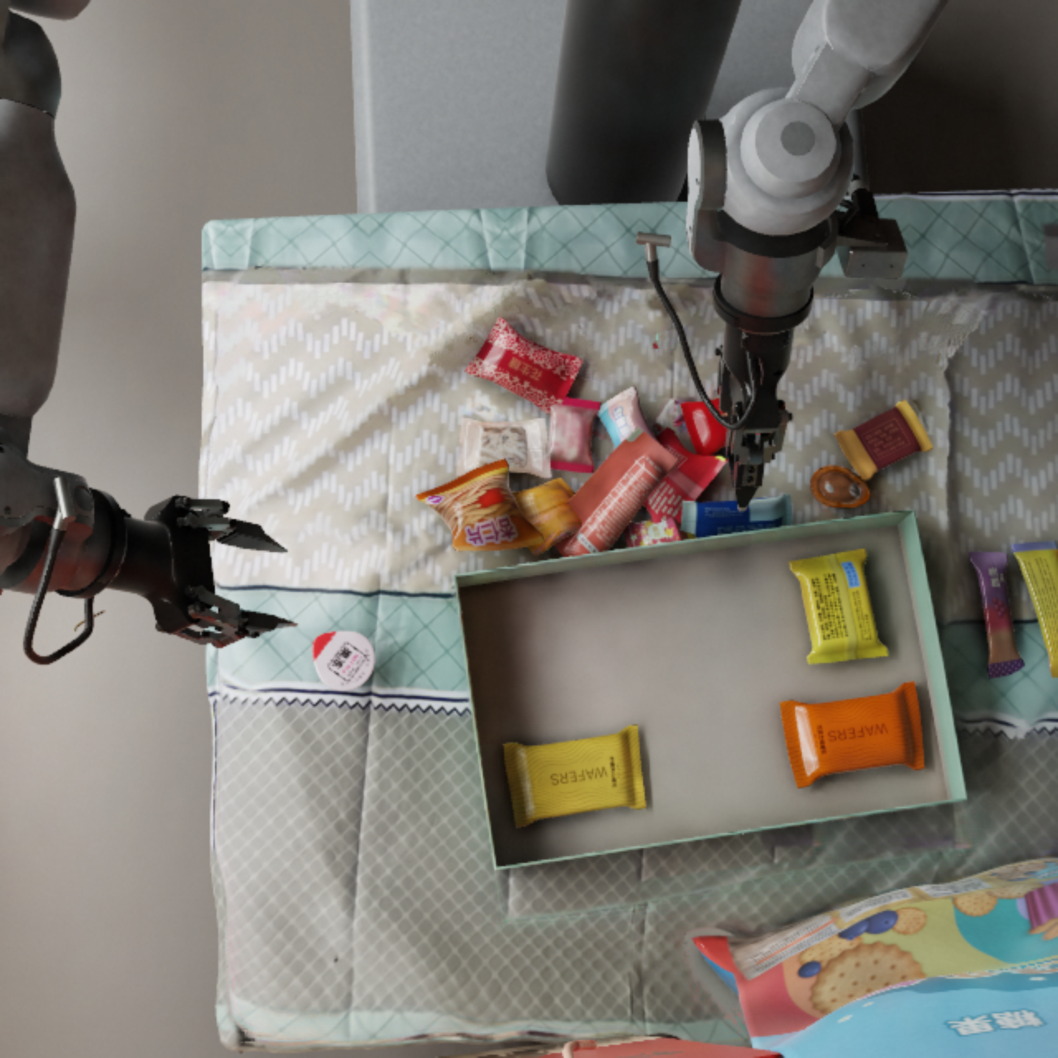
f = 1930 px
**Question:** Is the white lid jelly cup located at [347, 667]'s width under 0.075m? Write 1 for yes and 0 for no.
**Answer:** 1

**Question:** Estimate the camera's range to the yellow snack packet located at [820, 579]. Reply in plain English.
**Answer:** The camera sees the yellow snack packet located at [820, 579] at a depth of 1.5m.

